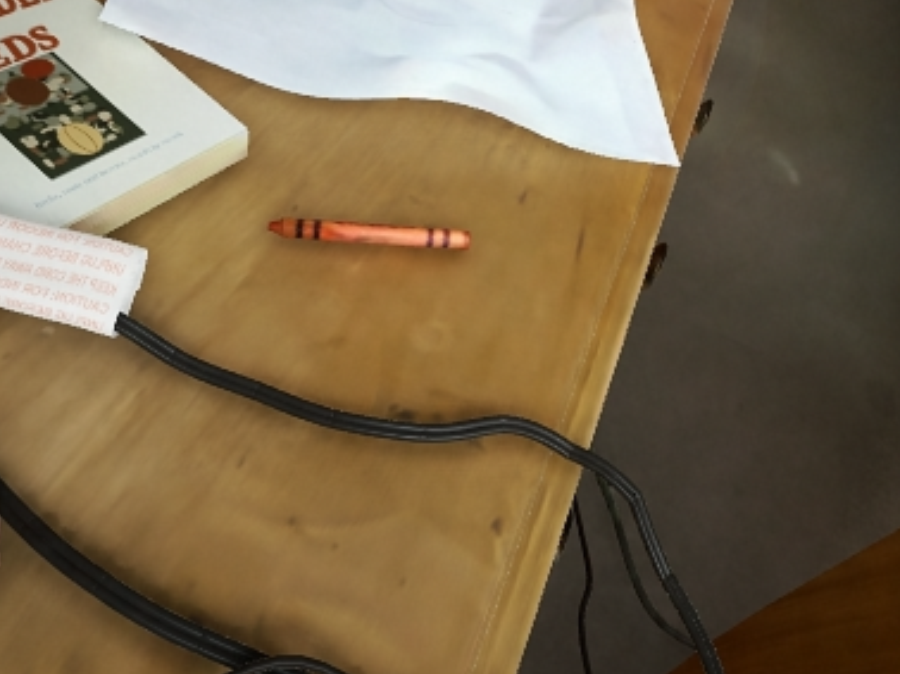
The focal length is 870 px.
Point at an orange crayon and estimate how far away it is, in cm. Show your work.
Position in the image: (405, 234)
Edges: (269, 226), (471, 240)
Span in pixels = √((471 − 269)² + (240 − 226)²) = 202 px
Actual span ≈ 7.9 cm
Depth = focal length × actual span ÷ span in pixels = 870 × 7.9 ÷ 202 = 34.0 cm
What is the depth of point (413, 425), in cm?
28.5
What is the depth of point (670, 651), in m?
1.032
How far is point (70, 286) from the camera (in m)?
0.274
